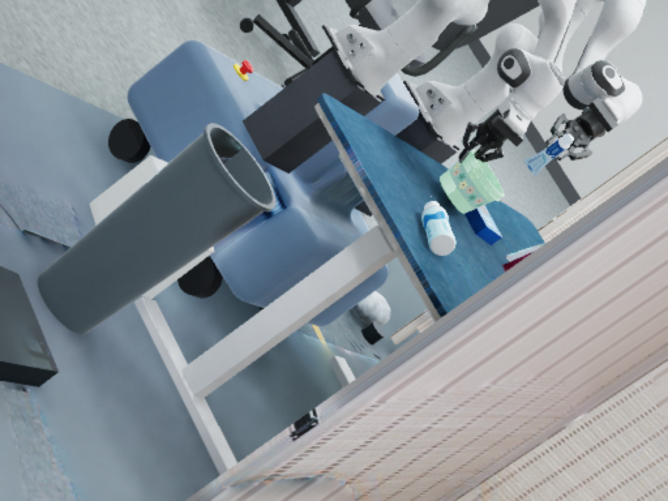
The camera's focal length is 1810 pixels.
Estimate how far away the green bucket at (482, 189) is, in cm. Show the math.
Real size: about 13.1 cm
Edge pixels: (456, 163), (484, 204)
Size in the image = sqrt((484 - 456)^2 + (204 - 163)^2) = 50 px
Distance = focal length * real size / size in the image = 1810 * 13.1 / 50 = 474.2 cm
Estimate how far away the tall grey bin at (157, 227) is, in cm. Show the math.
Real size: about 59.5 cm
Edge pixels: (42, 298), (253, 158)
Size in the image = sqrt((253 - 42)^2 + (298 - 158)^2) = 253 px
Distance = focal length * real size / size in the image = 1810 * 59.5 / 253 = 425.7 cm
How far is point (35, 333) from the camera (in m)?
3.96
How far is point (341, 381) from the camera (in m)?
5.58
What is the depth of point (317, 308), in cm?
444.0
